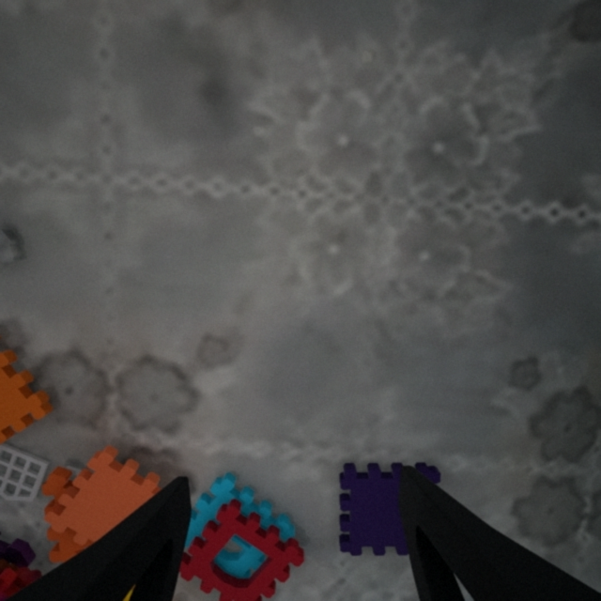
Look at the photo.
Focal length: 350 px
Compute the depth of the light orange solid square at column 100, row 515 in camera coordinates. Report lengths in cm. Tell me briefly.
Depth: 15.8 centimeters.
Which is the far one, the point at column 149, row 547 or the point at column 100, row 496? Answer in a sentence.
The point at column 100, row 496 lies farther out.
What depth does the camera see the point at column 159, row 545 at, in cm? Tell me briefly.
Depth: 8.0 centimeters.
Depth to the dark purple solid square at column 367, row 523, please. Report lengths in cm. Answer in a sentence.
That's 16.6 centimeters.
